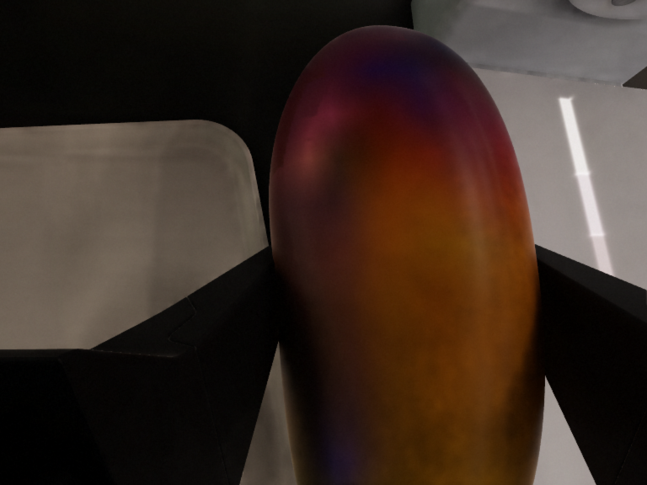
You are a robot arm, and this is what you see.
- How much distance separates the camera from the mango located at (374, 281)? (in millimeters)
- Roughly 80 millimeters
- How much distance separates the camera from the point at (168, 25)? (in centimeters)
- Roughly 29.9 centimeters
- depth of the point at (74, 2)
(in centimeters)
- Roughly 29.1 centimeters
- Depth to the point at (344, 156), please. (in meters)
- Roughly 0.087 meters
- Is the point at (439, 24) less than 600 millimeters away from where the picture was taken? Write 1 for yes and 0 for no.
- 1
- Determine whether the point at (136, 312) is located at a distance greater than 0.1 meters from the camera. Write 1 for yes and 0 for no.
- 1
